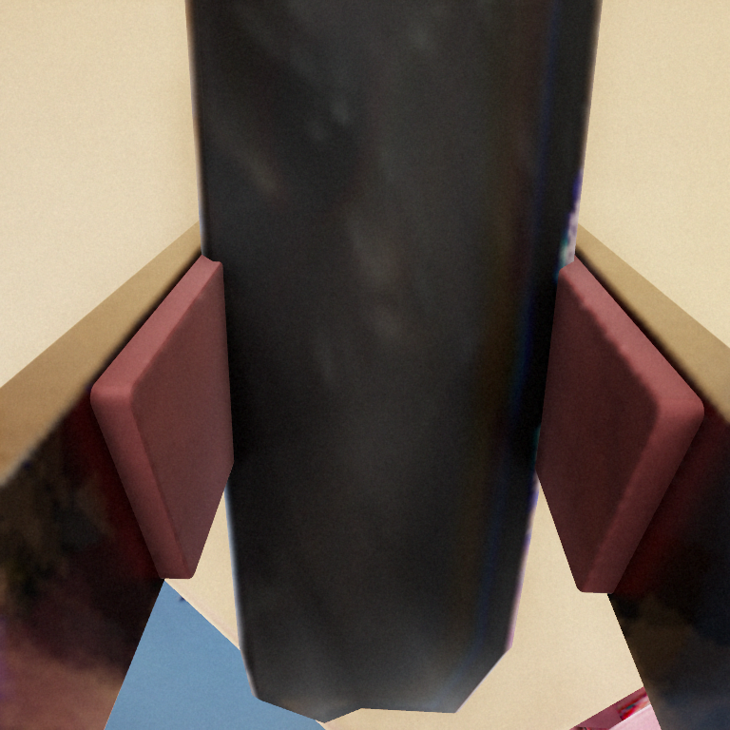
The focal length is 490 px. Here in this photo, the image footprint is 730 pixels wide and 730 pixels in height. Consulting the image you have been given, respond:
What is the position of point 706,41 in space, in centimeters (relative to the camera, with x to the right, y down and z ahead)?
(6.3, -6.0, 9.0)

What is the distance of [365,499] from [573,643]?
99 mm

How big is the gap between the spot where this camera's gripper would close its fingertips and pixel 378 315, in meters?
0.020

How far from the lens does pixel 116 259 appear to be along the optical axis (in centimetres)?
10.2

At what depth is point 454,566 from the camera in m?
0.064

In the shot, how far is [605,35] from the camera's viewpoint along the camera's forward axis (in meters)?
0.090

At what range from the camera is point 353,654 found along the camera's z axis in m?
0.068

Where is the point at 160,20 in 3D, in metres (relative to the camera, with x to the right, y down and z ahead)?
(-0.038, -0.064, 0.090)

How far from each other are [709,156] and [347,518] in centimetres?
9.8

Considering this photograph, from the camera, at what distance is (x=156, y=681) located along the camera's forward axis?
107.1 centimetres

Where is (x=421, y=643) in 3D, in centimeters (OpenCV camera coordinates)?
(0.8, 3.8, 6.7)

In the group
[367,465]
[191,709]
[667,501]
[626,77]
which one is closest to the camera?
[667,501]

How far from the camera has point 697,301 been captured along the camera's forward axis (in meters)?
0.102

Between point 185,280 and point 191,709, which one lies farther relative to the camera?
point 191,709

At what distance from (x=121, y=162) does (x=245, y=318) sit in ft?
0.211

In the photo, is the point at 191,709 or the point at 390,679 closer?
the point at 390,679

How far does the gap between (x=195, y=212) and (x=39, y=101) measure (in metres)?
0.035

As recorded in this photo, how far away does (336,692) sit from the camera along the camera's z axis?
69 millimetres

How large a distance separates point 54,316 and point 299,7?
87 millimetres

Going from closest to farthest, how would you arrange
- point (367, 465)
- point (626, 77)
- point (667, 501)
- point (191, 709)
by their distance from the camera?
point (667, 501)
point (367, 465)
point (626, 77)
point (191, 709)

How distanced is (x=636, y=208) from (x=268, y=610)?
99mm

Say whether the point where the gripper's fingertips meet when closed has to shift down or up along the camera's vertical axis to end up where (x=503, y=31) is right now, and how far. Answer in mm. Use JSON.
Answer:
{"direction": "up", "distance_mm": 22}

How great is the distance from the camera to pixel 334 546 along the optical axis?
63 mm

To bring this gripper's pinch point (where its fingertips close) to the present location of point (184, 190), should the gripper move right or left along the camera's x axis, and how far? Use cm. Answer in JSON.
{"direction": "left", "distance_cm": 4.0}

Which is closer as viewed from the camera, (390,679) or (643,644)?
(643,644)

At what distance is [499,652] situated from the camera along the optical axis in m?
0.067

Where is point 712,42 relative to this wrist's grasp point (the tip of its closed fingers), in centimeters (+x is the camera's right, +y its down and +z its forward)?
(6.1, -4.9, 1.5)
